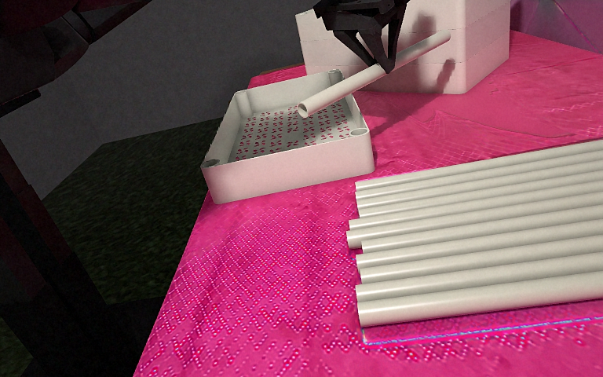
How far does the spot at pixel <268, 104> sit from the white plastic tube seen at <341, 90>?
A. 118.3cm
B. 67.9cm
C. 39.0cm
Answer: C
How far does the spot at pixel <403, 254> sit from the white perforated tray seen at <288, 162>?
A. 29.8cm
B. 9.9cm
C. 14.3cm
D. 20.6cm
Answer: D
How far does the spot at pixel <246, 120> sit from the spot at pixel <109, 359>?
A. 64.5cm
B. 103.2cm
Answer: A
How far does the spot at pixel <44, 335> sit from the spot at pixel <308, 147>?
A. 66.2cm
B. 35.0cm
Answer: A
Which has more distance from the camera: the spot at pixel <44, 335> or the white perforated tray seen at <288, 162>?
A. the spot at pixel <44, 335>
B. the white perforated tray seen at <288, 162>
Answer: A
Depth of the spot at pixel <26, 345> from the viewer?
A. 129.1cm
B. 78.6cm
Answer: B
